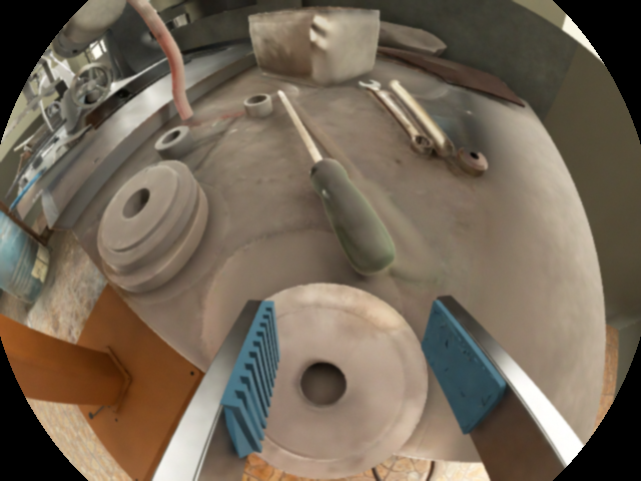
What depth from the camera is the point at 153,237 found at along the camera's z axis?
118 millimetres

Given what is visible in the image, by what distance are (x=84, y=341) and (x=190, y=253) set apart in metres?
0.97

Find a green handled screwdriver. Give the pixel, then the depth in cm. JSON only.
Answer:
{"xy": [362, 237], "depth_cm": 11.4}

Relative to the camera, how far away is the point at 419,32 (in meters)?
0.31

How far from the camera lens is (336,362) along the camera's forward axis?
100mm

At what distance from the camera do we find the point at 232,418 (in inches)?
1.29

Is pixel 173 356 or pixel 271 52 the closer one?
pixel 271 52

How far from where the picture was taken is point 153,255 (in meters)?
0.12

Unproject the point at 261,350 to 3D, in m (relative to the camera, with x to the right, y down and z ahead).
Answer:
(-0.015, 0.028, 0.053)

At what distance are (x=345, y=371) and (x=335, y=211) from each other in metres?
0.08

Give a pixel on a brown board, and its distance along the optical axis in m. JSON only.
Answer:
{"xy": [486, 80], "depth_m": 0.284}

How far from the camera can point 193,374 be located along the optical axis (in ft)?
1.58

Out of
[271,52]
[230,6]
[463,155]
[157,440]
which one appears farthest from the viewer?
[157,440]

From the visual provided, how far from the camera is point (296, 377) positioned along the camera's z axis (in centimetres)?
9.6

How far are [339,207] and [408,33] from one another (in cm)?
47.7

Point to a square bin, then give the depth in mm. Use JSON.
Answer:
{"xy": [286, 52], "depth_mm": 238}

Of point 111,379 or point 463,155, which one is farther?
point 111,379

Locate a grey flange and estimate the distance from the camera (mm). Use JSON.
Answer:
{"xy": [163, 183], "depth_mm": 138}

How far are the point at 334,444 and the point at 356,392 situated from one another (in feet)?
0.10

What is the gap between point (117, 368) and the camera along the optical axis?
1.470 feet

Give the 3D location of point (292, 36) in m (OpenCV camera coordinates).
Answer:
(-0.035, -0.258, 0.210)

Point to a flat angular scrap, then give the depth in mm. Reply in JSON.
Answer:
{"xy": [394, 35], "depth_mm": 317}
